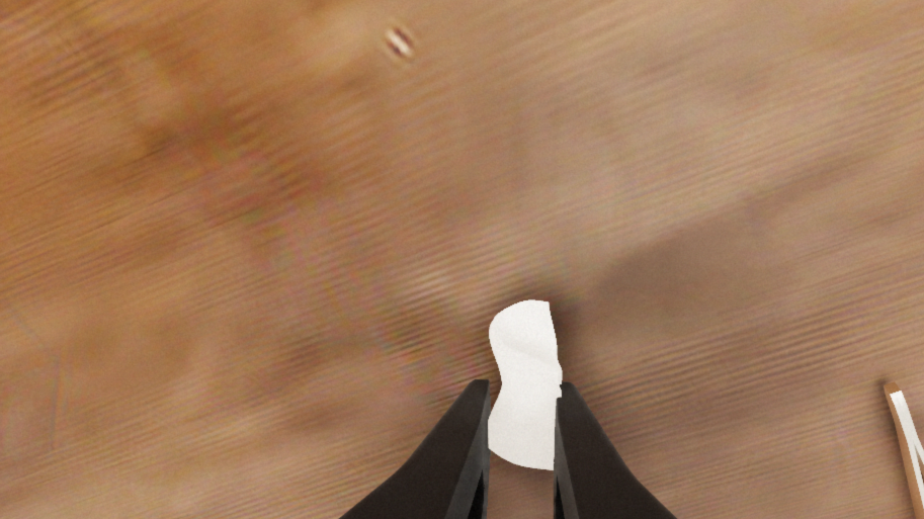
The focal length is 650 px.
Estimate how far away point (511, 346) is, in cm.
10.5
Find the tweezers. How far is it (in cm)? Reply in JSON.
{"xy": [911, 452], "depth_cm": 12.2}
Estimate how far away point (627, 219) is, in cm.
11.1
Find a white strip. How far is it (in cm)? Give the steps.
Position in the image: (512, 329)
Opposite edges: (524, 466), (525, 300)
Size in the image = sqrt((525 - 524)^2 + (466 - 300)^2) = 166 px
Real size: about 2.8 cm
Depth = focal length * real size / size in the image = 650 * 2.8 / 166 = 11.0 cm
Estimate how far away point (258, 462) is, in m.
0.14
